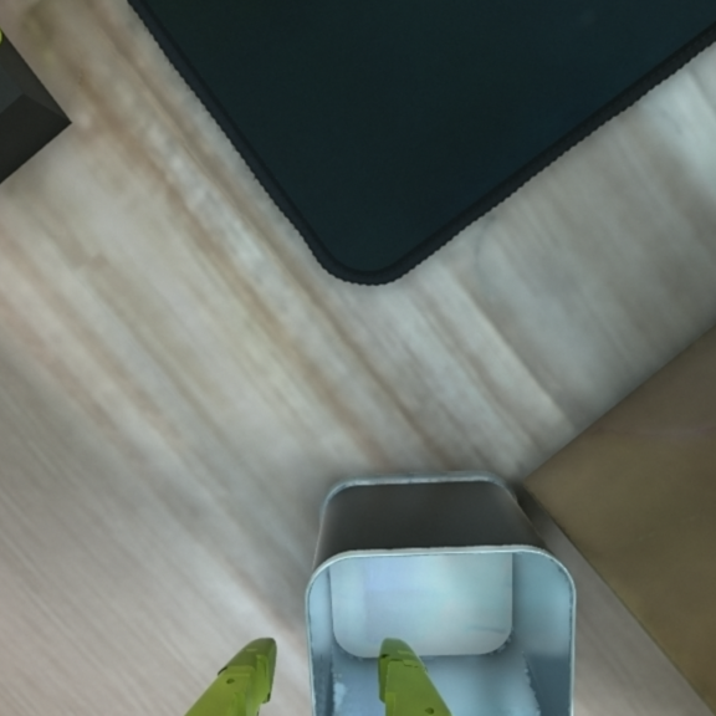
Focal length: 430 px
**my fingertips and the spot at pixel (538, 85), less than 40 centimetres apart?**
yep

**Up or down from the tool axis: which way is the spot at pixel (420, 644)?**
Shift down.

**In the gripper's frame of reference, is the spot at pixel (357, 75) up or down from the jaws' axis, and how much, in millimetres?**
The gripper should go 148 millimetres up.

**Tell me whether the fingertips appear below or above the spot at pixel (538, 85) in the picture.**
The fingertips appear below the spot at pixel (538, 85) in the picture.

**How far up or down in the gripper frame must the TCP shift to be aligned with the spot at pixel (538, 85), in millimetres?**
It's 145 millimetres up.

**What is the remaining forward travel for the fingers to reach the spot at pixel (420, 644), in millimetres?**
Around 31 millimetres forward.

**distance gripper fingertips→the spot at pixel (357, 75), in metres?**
It measures 0.152 metres.

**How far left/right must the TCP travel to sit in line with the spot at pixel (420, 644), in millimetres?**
Close to 28 millimetres to the right.

